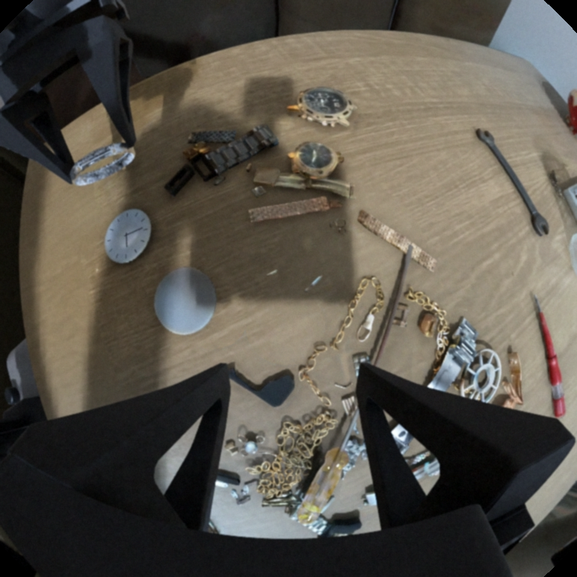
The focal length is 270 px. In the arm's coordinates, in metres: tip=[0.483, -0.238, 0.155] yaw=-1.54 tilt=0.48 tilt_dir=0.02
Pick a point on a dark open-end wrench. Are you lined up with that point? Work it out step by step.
Dark open-end wrench: at (518, 185)
Where the gripper would land: (291, 362)
Gap right in the picture ~ 0.234 m
Gap up in the picture ~ 0.154 m
Picture right, in the arm's axes = (cos(yaw), sin(yaw)) = (cos(-1.54), sin(-1.54)) = (0.031, -1.000)
Picture up, in the arm's axes = (-sin(yaw), cos(yaw)) = (1.000, 0.031)
Move = gap right * picture right + gap up * picture up = 0.234 * (0.031, -1.000) + 0.154 * (1.000, 0.031) = (0.161, -0.229) m
Goal = tip + move = (0.483, -0.238) + (0.161, -0.229) = (0.644, -0.467) m
Length of the move = sqrt(0.161**2 + (-0.229)**2) = 0.280 m
Lined up (within 0.02 m)? 0.280 >= 0.02, so no
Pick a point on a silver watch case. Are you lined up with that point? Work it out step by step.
Silver watch case: at (103, 157)
Where the gripper would land: (291, 362)
Gap right in the picture ~ -0.112 m
Gap up in the picture ~ 0.112 m
Picture right, in the arm's axes = (cos(yaw), sin(yaw)) = (cos(-1.54), sin(-1.54)) = (0.031, -1.000)
Picture up, in the arm's axes = (-sin(yaw), cos(yaw)) = (1.000, 0.031)
Move = gap right * picture right + gap up * picture up = -0.112 * (0.031, -1.000) + 0.112 * (1.000, 0.031) = (0.109, 0.115) m
Goal = tip + move = (0.483, -0.238) + (0.109, 0.115) = (0.592, -0.123) m
Length of the move = sqrt(0.109**2 + 0.115**2) = 0.158 m
Lined up (within 0.02 m)? 0.158 >= 0.02, so no
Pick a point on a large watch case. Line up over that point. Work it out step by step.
Large watch case: at (321, 108)
Where the gripper would land: (291, 362)
Gap right in the picture ~ 0.026 m
Gap up in the picture ~ 0.195 m
Picture right, in the arm's axes = (cos(yaw), sin(yaw)) = (cos(-1.54), sin(-1.54)) = (0.031, -1.000)
Picture up, in the arm's axes = (-sin(yaw), cos(yaw)) = (1.000, 0.031)
Move = gap right * picture right + gap up * picture up = 0.026 * (0.031, -1.000) + 0.195 * (1.000, 0.031) = (0.196, -0.020) m
Goal = tip + move = (0.483, -0.238) + (0.196, -0.020) = (0.679, -0.258) m
Length of the move = sqrt(0.196**2 + (-0.020)**2) = 0.197 m
Lined up to begin with (within 0.02 m)? 0.197 >= 0.02, so no
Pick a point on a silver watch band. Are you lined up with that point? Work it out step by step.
Silver watch band: at (454, 357)
Where the gripper would land: (291, 362)
Gap right in the picture ~ 0.114 m
Gap up in the picture ~ -0.004 m
Picture right, in the arm's axes = (cos(yaw), sin(yaw)) = (cos(-1.54), sin(-1.54)) = (0.031, -1.000)
Picture up, in the arm's axes = (-sin(yaw), cos(yaw)) = (1.000, 0.031)
Move = gap right * picture right + gap up * picture up = 0.114 * (0.031, -1.000) + (-0.004) * (1.000, 0.031) = (0.000, -0.114) m
Goal = tip + move = (0.483, -0.238) + (0.000, -0.114) = (0.483, -0.352) m
Length of the move = sqrt(0.000**2 + (-0.114)**2) = 0.114 m
Lined up (within 0.02 m)? 0.114 >= 0.02, so no
